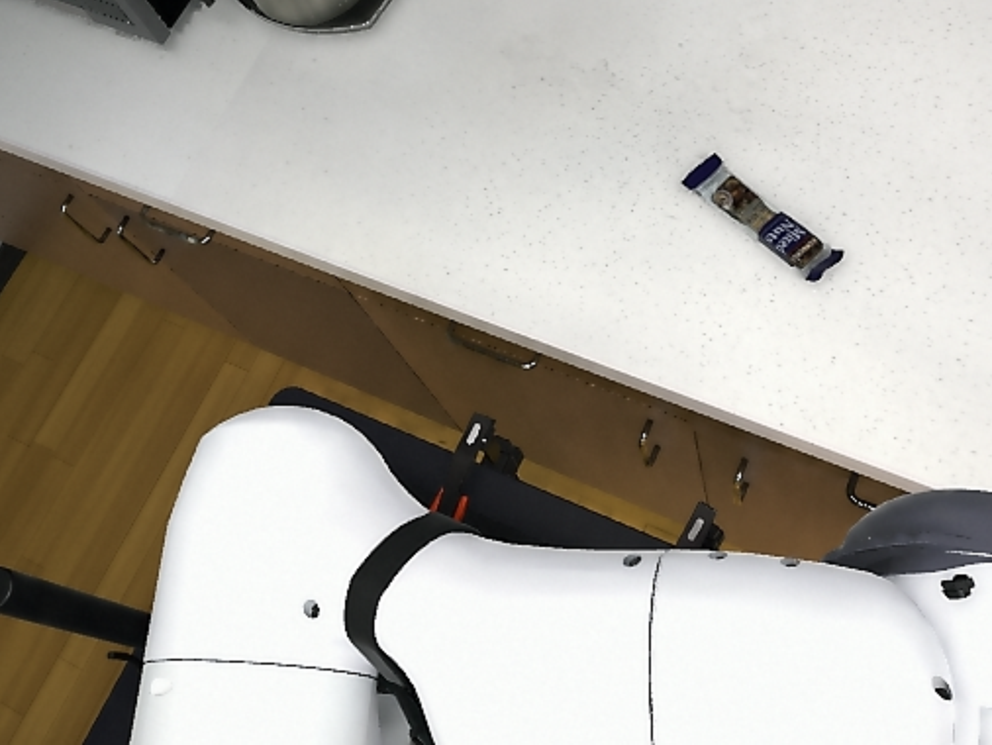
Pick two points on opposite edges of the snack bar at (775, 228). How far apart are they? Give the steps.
Real size ≈ 15.7 cm
Edge pixels: (696, 168), (828, 268)
Size in the image = √((828 - 696)² + (268 - 168)²) = 166 px
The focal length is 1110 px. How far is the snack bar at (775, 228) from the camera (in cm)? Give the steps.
Depth = focal length · real size / size in the image = 1110 · 15.7 / 166 = 105.0 cm
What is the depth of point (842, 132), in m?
1.050
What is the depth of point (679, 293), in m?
1.019
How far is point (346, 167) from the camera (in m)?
1.160
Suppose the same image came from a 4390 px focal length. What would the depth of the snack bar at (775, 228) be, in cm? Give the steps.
Depth = focal length · real size / size in the image = 4390 · 15.7 / 166 = 415.2 cm
